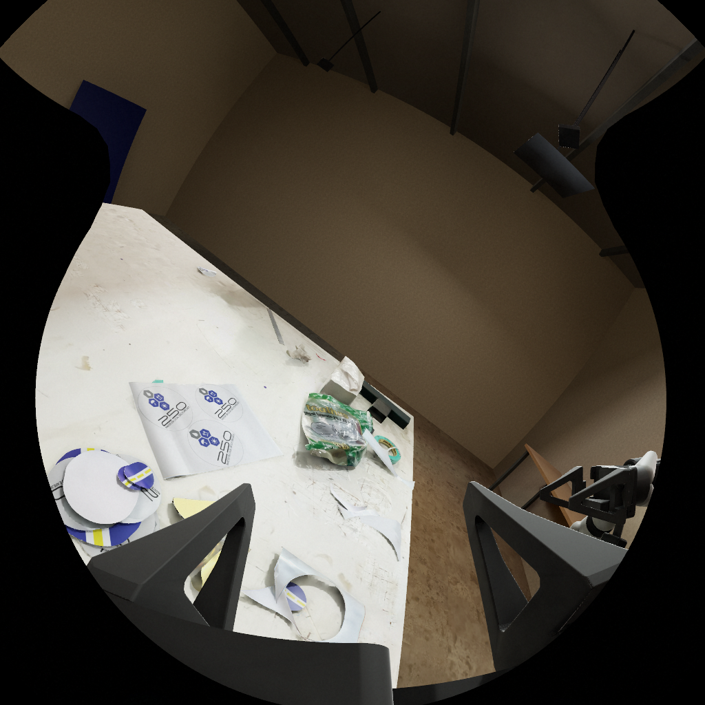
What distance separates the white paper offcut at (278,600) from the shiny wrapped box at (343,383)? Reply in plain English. ~70 centimetres
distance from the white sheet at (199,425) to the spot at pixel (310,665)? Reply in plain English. Roughly 63 centimetres in a straight line.
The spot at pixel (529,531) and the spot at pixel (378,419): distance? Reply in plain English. 110 centimetres
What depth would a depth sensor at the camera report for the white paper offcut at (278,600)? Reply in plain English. The white paper offcut at (278,600) sits about 37 centimetres away.
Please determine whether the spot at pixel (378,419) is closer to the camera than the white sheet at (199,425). no
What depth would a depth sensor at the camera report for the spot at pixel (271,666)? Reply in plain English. The camera is 4 centimetres from the spot at pixel (271,666).
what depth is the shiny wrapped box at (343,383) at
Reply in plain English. Approximately 101 centimetres.
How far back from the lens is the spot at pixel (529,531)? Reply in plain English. Roughly 7 centimetres from the viewpoint.
